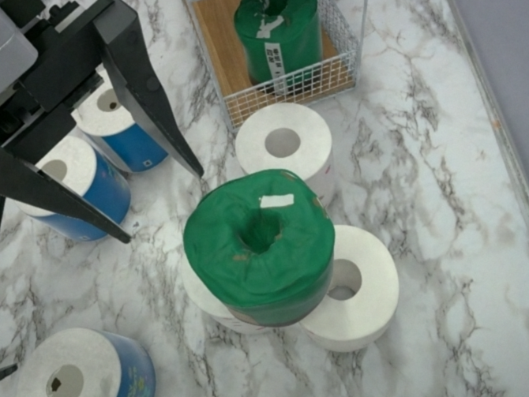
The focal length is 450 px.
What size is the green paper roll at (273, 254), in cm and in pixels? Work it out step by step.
Actual size: about 13.2 cm
Edges: (214, 189), (318, 304)
Size in pixels = sqrt((318 - 214)^2 + (304 - 189)^2) = 155 px
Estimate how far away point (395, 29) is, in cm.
69.4
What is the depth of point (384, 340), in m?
0.510
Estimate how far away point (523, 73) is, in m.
0.536
